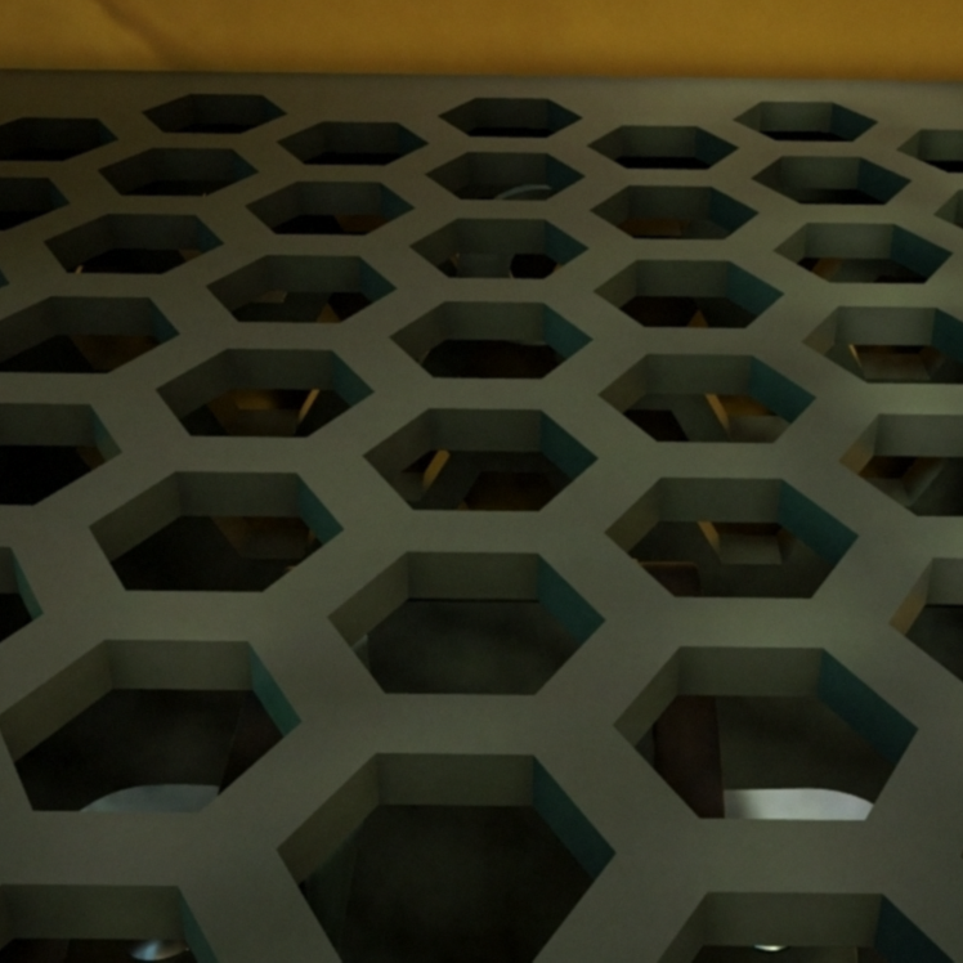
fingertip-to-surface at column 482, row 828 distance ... 1.3in
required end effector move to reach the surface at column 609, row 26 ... right 0.5in; up 1.6in; forward 2.3in
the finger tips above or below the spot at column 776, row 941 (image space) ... above
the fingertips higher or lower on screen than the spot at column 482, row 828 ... higher
